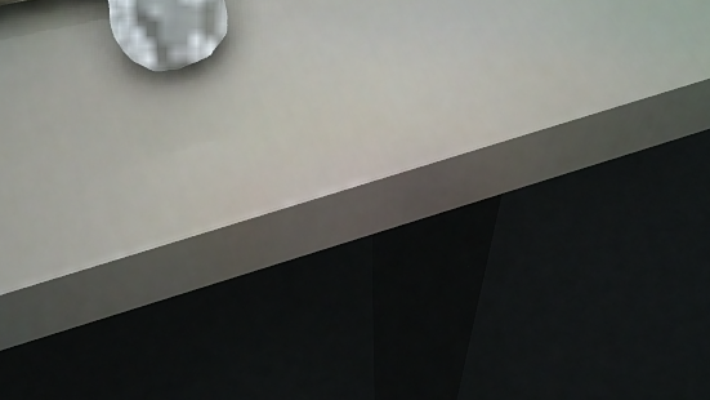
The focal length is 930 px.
farther from camera: the point at (554, 223) than the small cylinder at (181, 29)? Write 1 for yes and 0 for no. Answer: 1
How far into the scene is the point at (692, 296), counting from the camera? Answer: 0.952 m
I wonder if the point at (294, 247) is further away from the camera than the point at (660, 389). Write 1 for yes and 0 for no. Answer: 0
When you look at this picture and think about how far things are from the camera, which would you say is nearer, the point at (114, 173) or the point at (479, 310)? Answer: the point at (114, 173)
Tell me how far into the scene the point at (333, 208) sits, measured from the camera. Answer: 0.152 m
What's the distance between the point at (114, 173) and the small cylinder at (181, 29)? Answer: 0.026 m
The point at (660, 389) and the point at (333, 208): distance? Answer: 0.829 m
